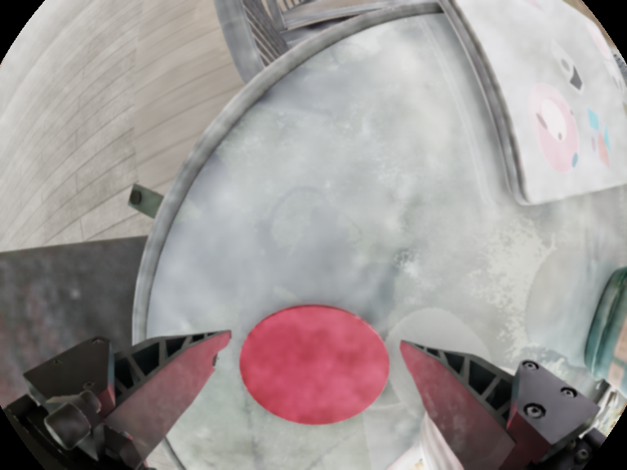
Estimate, in the real 3D scene, the distance from pixel (39, 258) to the red round coaster located at (317, 387). Answer in inches. No need to be exact. Digits only.
=> 9
distance from camera to pixel (126, 48) (inches)? No need to be exact. Digits only.
=> 33
Camera distance of the red round coaster located at (317, 387) (inches)? No need to be exact. Digits only.
=> 5
I need to know which is nearer the camera, pixel (365, 330) or pixel (139, 201).
=> pixel (365, 330)
Checking: how far is pixel (39, 258) from my camera right now (inches)? No need to be exact. Digits only.
=> 4
What's farther from the viewpoint: pixel (518, 192) or pixel (121, 64)?
=> pixel (121, 64)
Can you tell how far pixel (426, 426) is from the camera (inches)? No need to be exact. Digits only.
=> 4
